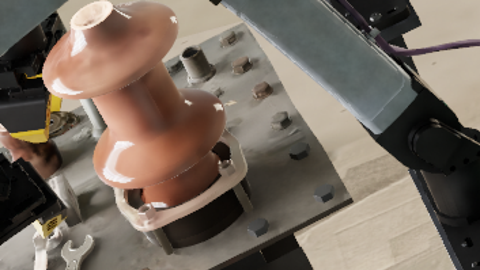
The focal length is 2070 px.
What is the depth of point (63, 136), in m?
2.219
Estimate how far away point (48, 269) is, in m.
2.030
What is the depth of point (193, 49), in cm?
219.8
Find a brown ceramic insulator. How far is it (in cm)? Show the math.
Pixel: (150, 135)
Opposite edges: (86, 5), (189, 199)
Apparent span = √((189 - 86)² + (199 - 5)²) = 220 px
Real span ≈ 20.7 cm
Depth = focal length × real span / apparent span = 2070 × 20.7 / 220 = 194.8 cm
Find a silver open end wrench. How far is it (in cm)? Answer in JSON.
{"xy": [74, 267], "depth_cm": 200.4}
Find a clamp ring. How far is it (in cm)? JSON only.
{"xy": [159, 229], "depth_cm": 195.3}
